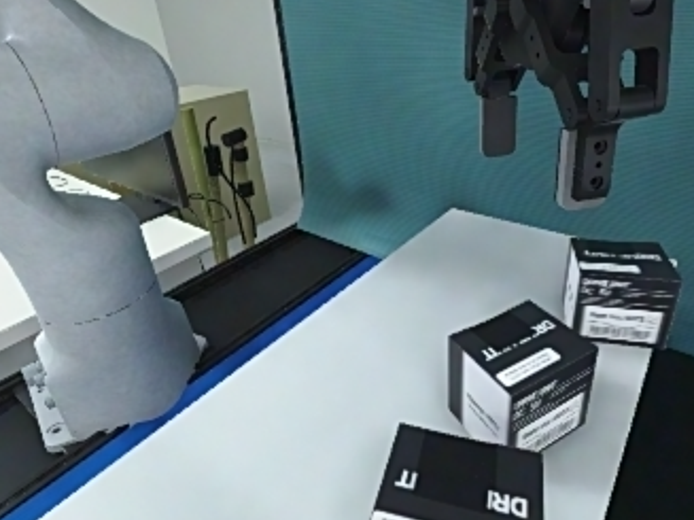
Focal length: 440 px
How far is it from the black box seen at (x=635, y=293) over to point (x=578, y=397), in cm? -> 9 centimeters
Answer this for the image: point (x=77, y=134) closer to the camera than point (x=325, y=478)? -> No
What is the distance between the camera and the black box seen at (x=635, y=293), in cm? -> 27 centimeters
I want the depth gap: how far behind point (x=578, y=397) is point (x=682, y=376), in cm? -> 16 centimeters
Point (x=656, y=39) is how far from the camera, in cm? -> 14 centimeters
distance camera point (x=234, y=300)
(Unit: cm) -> 71 centimeters
